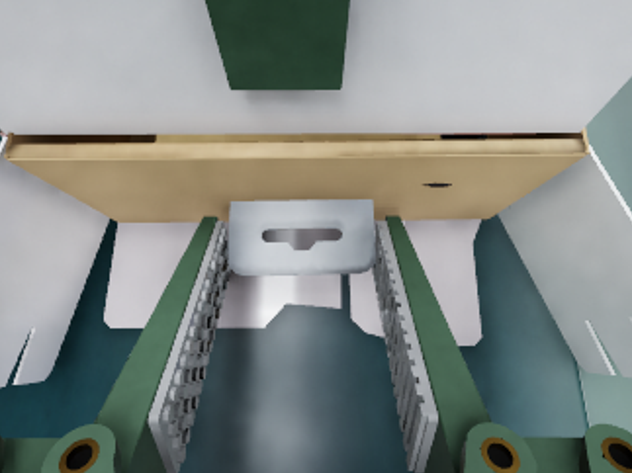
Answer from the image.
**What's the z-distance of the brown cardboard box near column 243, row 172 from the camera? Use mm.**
Its depth is about 118 millimetres.

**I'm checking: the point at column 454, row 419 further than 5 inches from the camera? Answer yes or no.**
No.

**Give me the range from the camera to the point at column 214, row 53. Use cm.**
I'd say 8.4 centimetres.

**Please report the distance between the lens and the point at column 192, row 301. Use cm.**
It's about 10.5 centimetres away.

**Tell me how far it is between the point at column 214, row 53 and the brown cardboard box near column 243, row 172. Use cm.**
About 3.9 centimetres apart.

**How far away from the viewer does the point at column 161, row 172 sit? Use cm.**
11.7 centimetres from the camera.

